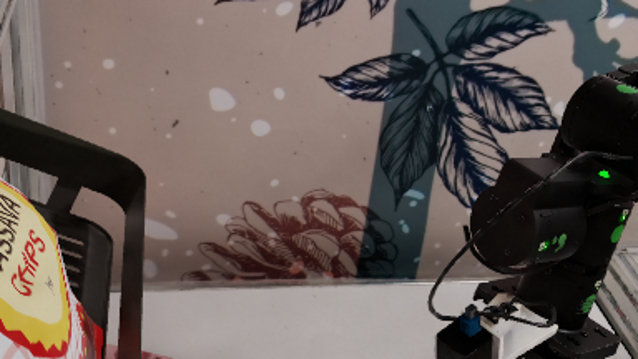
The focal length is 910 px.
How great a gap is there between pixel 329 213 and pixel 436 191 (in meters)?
0.145

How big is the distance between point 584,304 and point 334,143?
0.525 m

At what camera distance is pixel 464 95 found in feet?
3.724

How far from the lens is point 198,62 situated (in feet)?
3.472

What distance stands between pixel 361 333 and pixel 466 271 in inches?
10.36

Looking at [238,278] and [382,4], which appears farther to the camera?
[238,278]

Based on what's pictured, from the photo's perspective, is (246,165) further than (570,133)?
Yes

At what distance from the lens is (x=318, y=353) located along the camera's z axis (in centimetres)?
105.9

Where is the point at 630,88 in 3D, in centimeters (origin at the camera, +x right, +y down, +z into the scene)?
(22.0, -6.4, 63.7)

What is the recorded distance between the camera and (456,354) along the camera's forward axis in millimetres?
622

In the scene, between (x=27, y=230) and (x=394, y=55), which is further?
(x=394, y=55)

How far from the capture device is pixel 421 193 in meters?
1.208

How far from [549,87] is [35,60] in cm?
62.0

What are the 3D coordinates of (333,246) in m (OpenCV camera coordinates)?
(0.019, 0.091, 1.234)

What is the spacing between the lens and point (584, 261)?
2.142 ft

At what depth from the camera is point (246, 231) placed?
1.198 m

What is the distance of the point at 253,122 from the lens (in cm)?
111.0
